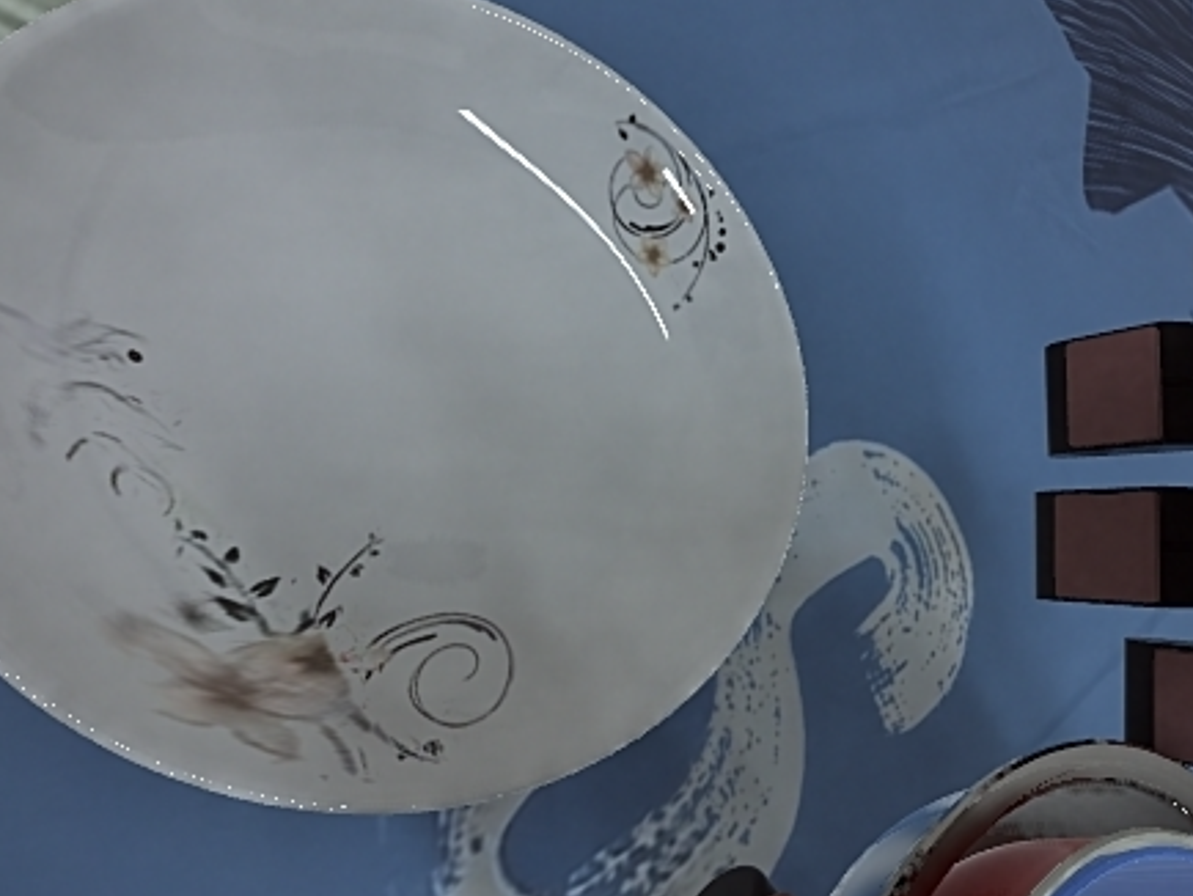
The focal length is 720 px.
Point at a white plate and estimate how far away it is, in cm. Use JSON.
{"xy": [427, 366], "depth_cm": 16.8}
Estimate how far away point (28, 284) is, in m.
0.129
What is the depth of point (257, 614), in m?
0.141
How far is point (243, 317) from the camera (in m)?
0.152
